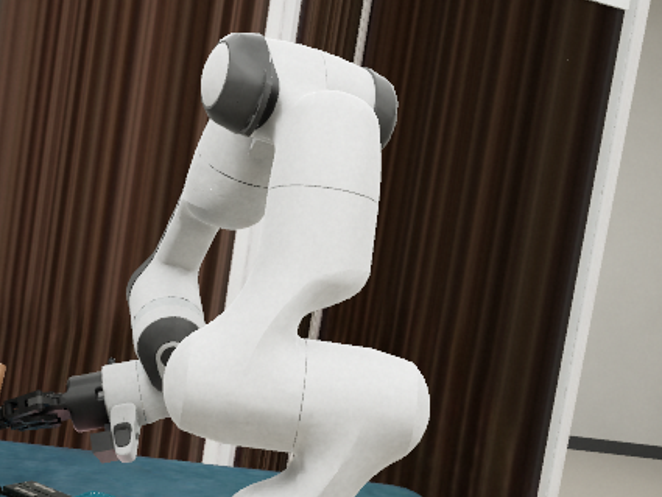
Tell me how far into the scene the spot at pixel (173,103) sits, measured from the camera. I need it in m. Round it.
2.2 meters
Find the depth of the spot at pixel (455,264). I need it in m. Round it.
2.1 meters
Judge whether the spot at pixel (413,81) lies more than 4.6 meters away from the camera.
no
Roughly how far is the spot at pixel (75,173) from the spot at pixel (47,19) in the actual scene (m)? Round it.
0.3 meters
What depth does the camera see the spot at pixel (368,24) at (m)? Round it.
2.0 meters
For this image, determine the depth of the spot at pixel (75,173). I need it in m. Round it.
2.1 meters
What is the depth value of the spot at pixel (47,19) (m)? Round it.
2.1 meters
